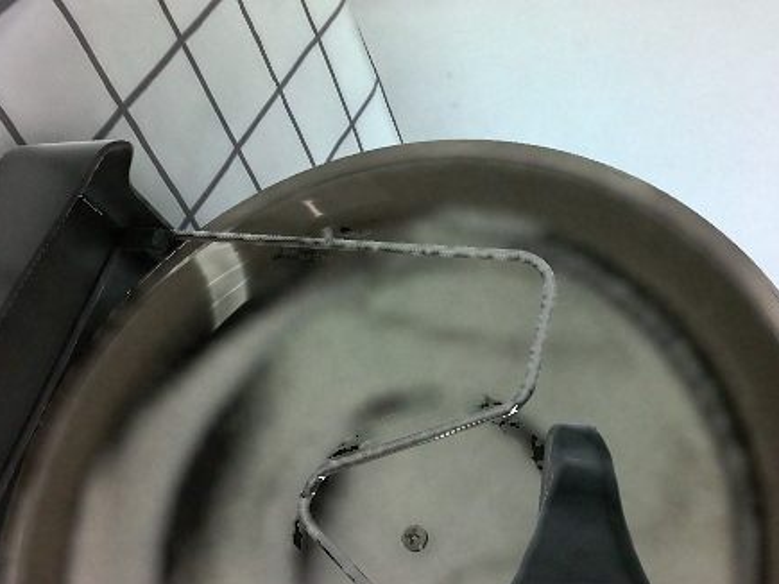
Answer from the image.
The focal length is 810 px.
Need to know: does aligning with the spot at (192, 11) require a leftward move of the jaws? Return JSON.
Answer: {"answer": true}
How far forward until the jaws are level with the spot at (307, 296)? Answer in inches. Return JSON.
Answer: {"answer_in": 5.9}
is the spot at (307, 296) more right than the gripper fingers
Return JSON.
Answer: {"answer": false}
